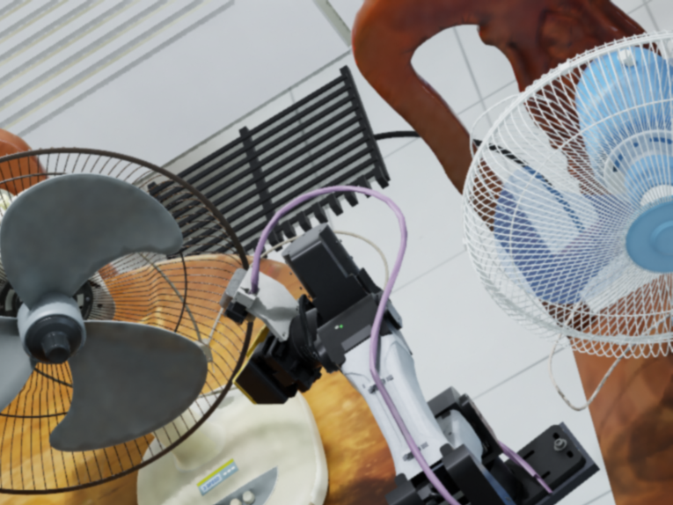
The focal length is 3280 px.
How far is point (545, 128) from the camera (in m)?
3.864
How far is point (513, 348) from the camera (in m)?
4.721
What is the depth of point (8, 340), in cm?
344.9
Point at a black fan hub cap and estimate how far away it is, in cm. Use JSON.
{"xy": [51, 340], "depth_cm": 339.3}
